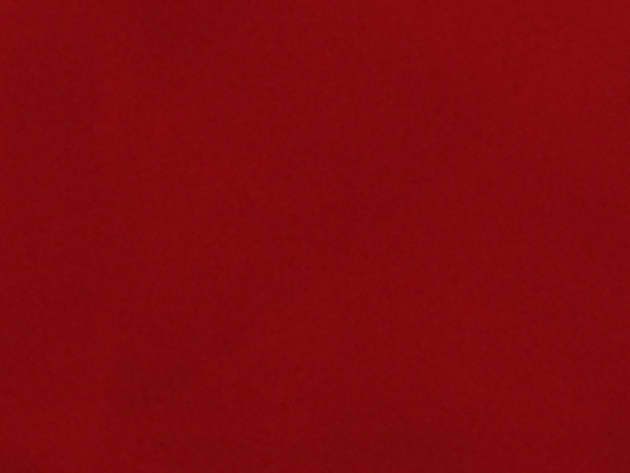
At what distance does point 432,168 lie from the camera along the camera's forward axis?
0.228 feet

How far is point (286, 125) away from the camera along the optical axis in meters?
0.070

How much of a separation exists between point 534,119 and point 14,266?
3.5cm

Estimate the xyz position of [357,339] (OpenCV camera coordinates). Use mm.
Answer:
(3, 7, 70)

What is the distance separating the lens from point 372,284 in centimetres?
7.0

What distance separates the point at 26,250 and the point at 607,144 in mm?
38

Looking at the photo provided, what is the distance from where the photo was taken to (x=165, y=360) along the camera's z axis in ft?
0.232

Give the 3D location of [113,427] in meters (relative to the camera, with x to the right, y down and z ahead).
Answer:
(-0.013, 0.013, 0.071)

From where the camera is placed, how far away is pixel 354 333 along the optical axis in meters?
0.070

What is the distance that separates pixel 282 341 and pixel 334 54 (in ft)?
0.062

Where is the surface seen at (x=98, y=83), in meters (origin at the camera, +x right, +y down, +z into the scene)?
(-0.014, -0.010, 0.070)

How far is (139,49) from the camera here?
0.070 metres

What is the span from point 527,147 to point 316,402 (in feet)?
0.070

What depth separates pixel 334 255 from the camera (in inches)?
2.75

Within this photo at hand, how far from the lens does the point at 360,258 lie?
0.070m

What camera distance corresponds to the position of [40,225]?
0.071 meters
